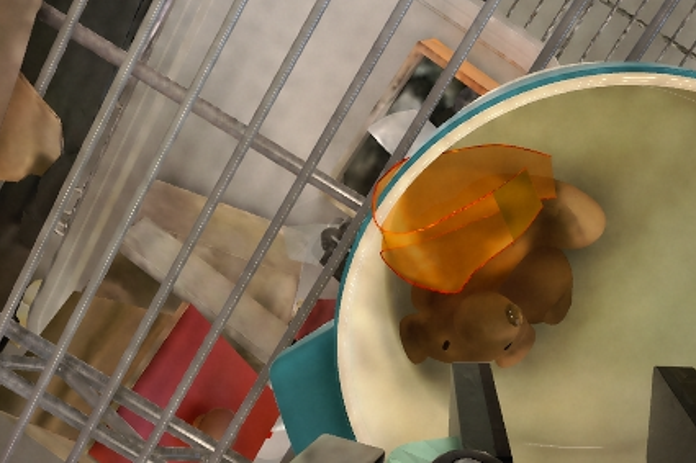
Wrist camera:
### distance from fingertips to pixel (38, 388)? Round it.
Approx. 19 cm

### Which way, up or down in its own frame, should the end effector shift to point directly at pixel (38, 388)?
Down

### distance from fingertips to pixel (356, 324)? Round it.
Approx. 6 cm

